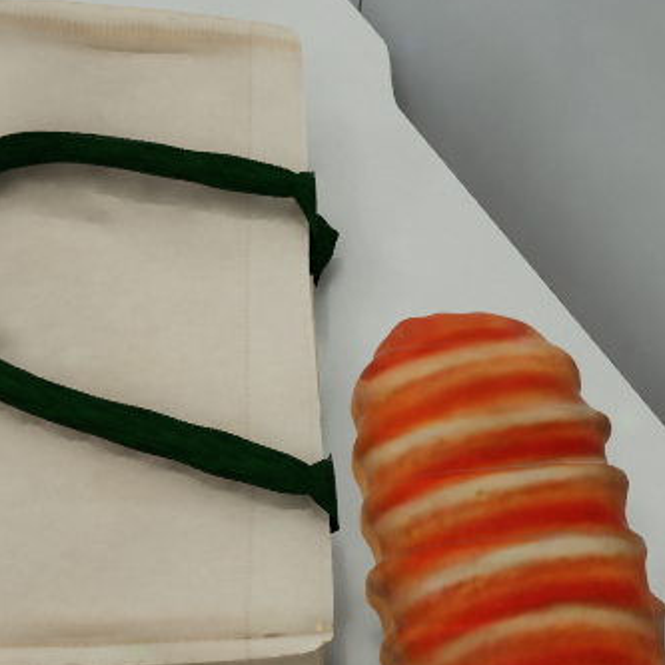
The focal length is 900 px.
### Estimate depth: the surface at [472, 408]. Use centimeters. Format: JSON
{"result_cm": 21.5}

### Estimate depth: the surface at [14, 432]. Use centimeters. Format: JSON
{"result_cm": 31.5}

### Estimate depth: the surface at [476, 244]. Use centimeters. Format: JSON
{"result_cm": 47.5}

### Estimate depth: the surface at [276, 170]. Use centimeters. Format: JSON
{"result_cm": 37.5}

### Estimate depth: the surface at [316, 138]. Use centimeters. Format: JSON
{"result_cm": 51.0}

